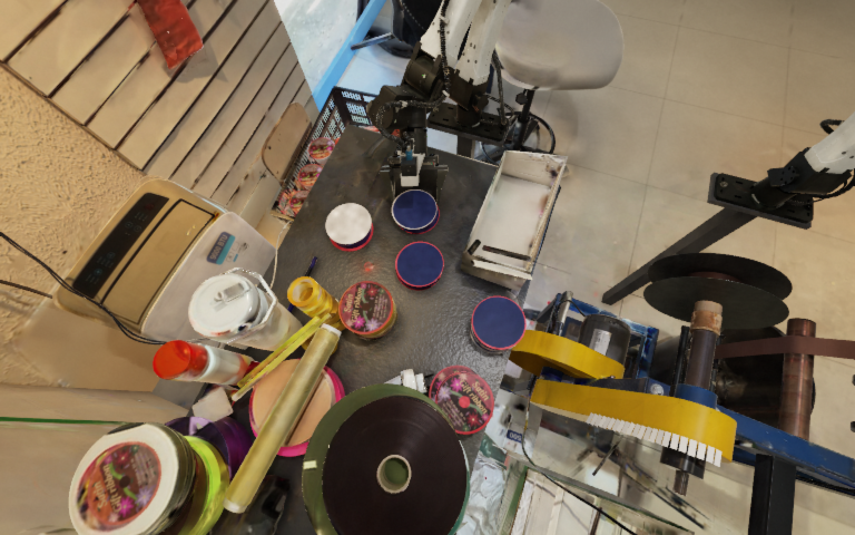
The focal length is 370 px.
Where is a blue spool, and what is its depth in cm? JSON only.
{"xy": [419, 213], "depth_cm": 77.6}
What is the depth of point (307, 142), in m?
1.359
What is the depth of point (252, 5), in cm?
138.7
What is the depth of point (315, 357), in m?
0.598
